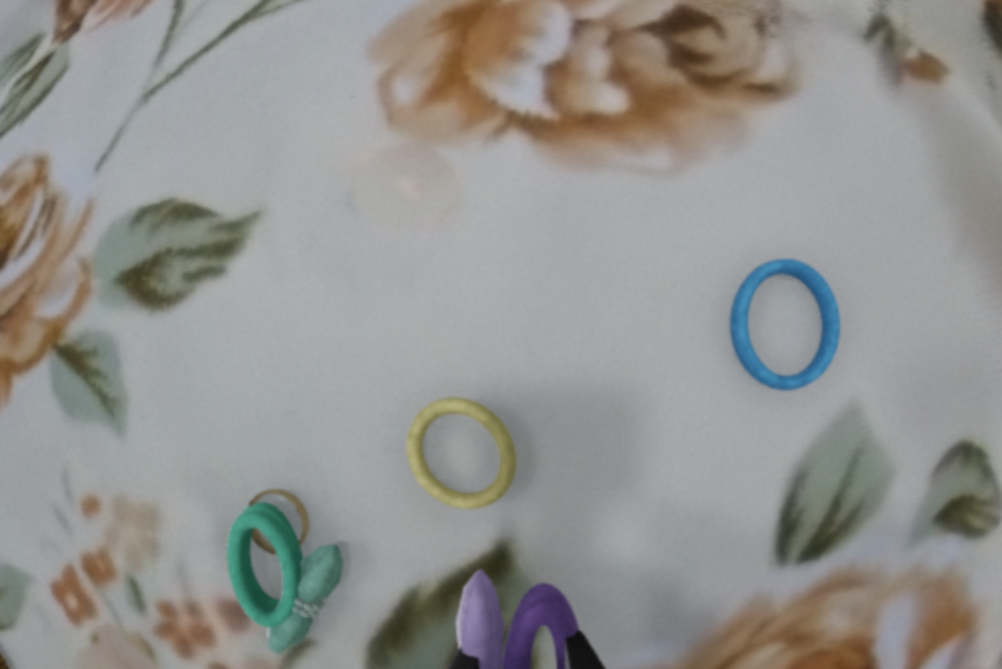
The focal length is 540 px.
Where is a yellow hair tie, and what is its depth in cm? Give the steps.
Pixel: (418, 428)
Edges: (406, 452), (516, 452)
Size in pixels = 516 − 406 = 110 px
True size ≈ 3.0 cm
Distance from the camera = focal length × true size ÷ size in pixels = 540 × 3.0 ÷ 110 = 14.7 cm
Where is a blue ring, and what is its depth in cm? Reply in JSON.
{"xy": [759, 276], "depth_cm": 15.0}
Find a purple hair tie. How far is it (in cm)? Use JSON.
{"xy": [547, 605], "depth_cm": 8.4}
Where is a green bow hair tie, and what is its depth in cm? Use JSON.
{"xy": [318, 567], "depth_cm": 13.7}
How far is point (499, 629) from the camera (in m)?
0.086
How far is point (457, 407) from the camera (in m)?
0.146
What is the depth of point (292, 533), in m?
0.144
